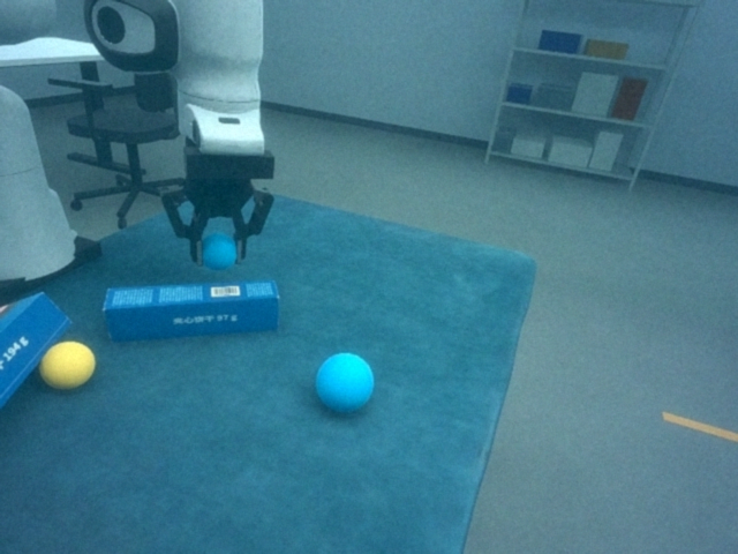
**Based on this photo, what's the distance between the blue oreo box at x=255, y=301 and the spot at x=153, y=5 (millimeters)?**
331

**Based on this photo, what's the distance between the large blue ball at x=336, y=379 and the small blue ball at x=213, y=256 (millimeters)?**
243

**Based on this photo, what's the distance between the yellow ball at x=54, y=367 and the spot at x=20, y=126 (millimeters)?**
319

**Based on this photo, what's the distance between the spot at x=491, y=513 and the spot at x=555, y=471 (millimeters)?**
263

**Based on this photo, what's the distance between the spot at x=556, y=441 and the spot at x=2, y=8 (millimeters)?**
1588

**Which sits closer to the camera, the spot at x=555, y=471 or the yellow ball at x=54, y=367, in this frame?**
yellow ball at x=54, y=367

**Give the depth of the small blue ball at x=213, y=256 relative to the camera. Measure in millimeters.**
605

